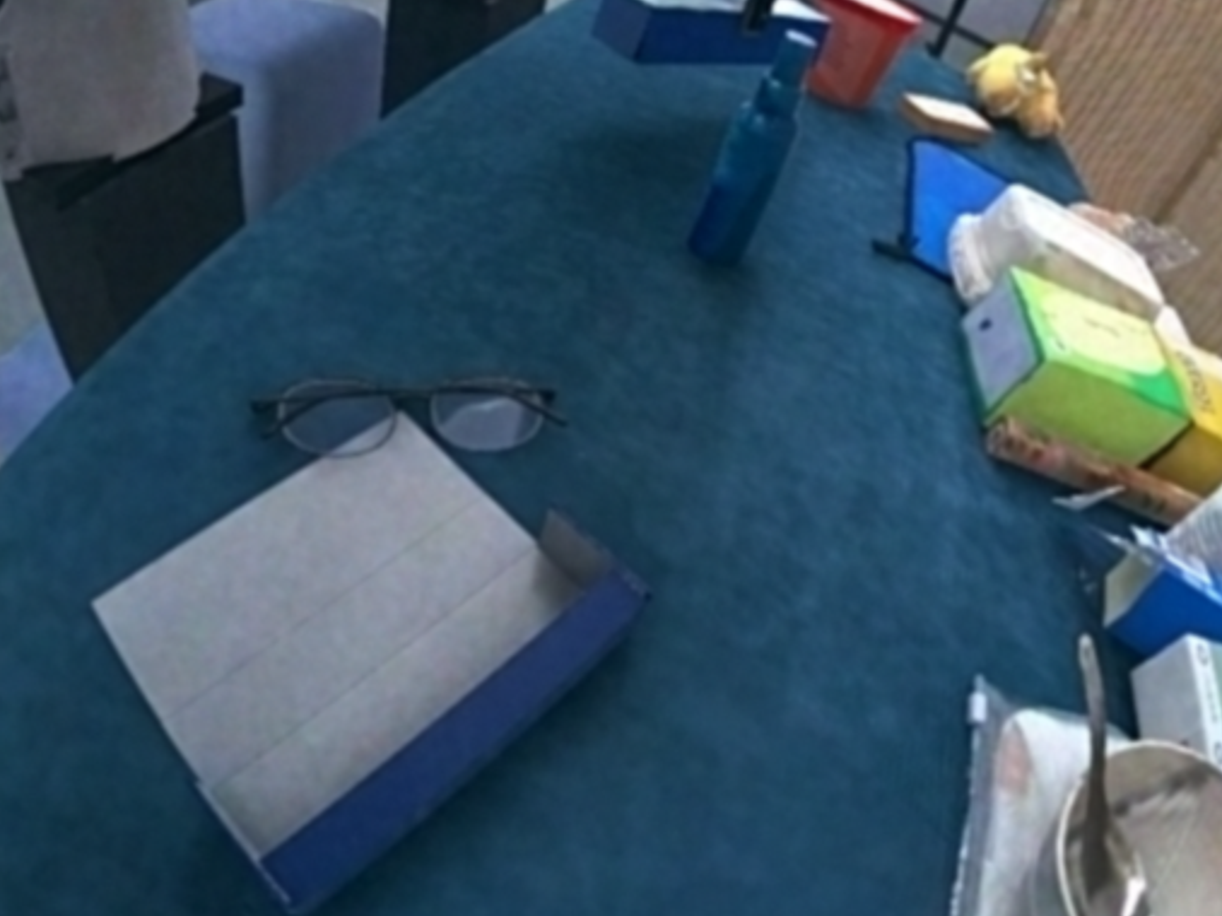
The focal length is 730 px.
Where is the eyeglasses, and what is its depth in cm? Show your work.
Location: (357, 430)
Edge pixels: (277, 417), (564, 417)
Size in the image = 564 - 277 = 287 px
Real size ≈ 12.4 cm
Distance from the camera = focal length × real size / size in the image = 730 × 12.4 / 287 = 31.5 cm
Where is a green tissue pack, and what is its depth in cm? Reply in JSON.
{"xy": [1071, 345], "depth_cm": 36.9}
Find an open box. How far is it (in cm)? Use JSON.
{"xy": [314, 741], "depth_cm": 21.4}
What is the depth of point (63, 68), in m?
0.324
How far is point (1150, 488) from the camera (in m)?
0.381
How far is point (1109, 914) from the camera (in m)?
0.196
